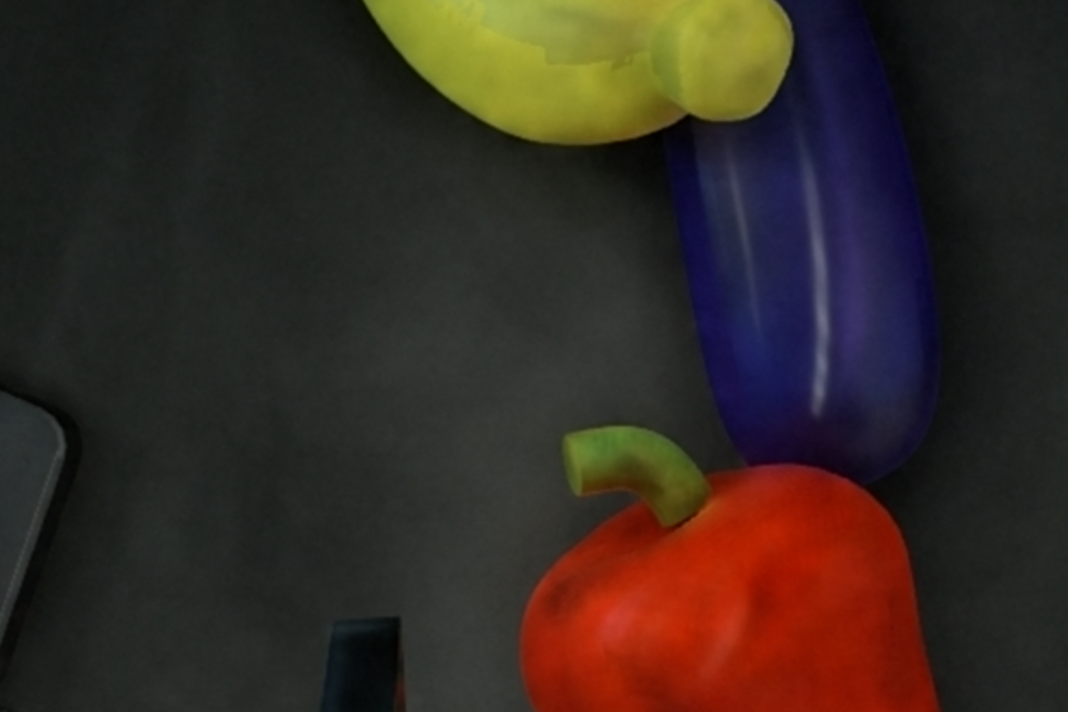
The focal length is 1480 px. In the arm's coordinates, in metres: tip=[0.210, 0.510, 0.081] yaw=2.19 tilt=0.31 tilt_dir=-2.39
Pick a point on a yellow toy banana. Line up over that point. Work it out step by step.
Yellow toy banana: pixel (645, 35)
Where the gripper would land: (690, 596)
Gap right in the image ≈ -0.008 m
Gap up in the image ≈ 0.067 m
Image right, in the arm's axes = (cos(yaw), sin(yaw)) = (cos(2.19), sin(2.19)) = (-0.580, 0.814)
Image up, in the arm's axes = (-sin(yaw), cos(yaw)) = (-0.814, -0.580)
Move = gap right · image right + gap up · image up = -0.008 · (-0.580, 0.814) + 0.067 · (-0.814, -0.580) = (-0.050, -0.045) m
New position = tip + move = (0.210, 0.510) + (-0.050, -0.045) = (0.160, 0.465) m
Distance to move = √((-0.050)² + (-0.045)²) = 0.067 m
Lined up already (within 0.02 m)? 0.067 ≥ 0.02, so no
